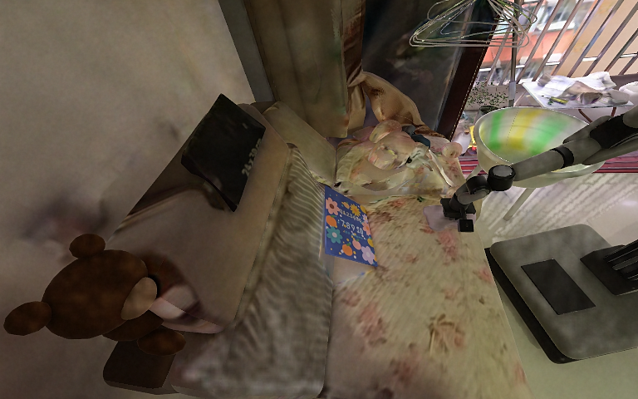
Could you work out the distance between the stool @ (518,201) and the blue picture book @ (342,212)? No need to be exact. Answer: I'd say 102 centimetres.
Could you work out the distance between the black box @ (226,143) and the brown plush doll @ (115,287)? No need to be exact. Answer: I'd say 39 centimetres.
Could you work out the distance between the spot at pixel (338,319) and the spot at pixel (396,154)? No need to be exact. Answer: I'd say 68 centimetres.
Could you work out the distance between the spot at pixel (560,157) and the spot at pixel (253,228)? No need to be exact. Answer: I'd say 87 centimetres.
Could you work out the distance between the spot at pixel (526,256) and the spot at pixel (233,333)? No need to be exact. Answer: I'd say 123 centimetres.
Compute the depth of the stool @ (518,201) in camera coordinates. No need to be exact. Answer: About 121 centimetres.
Estimate depth: the blue picture book @ (342,212). No need to be exact. Answer: Looks like 90 centimetres.
Where along the depth axis is the brown plush doll @ (115,287), counting from the camera? No need to be exact. Answer: Close to 33 centimetres.
